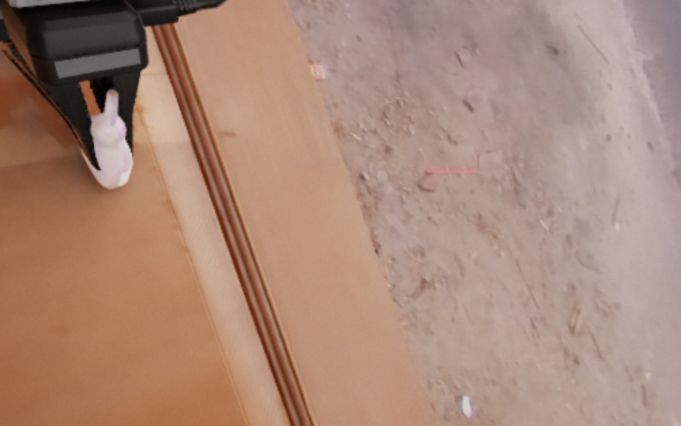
The depth of the small white glue bottle at (119, 173) is 279 millimetres.
Seen from the camera, of the surface at (173, 260) and the surface at (593, 422) the further one is the surface at (593, 422).
Of the two, the surface at (527, 242) and the surface at (98, 153), the one nearest the camera is the surface at (98, 153).
The surface at (322, 37) appears at a camera distance of 1443 millimetres.
The surface at (255, 283) lies at roughly 332 millimetres from the camera.
The surface at (330, 413) has a depth from the camera of 330 millimetres.
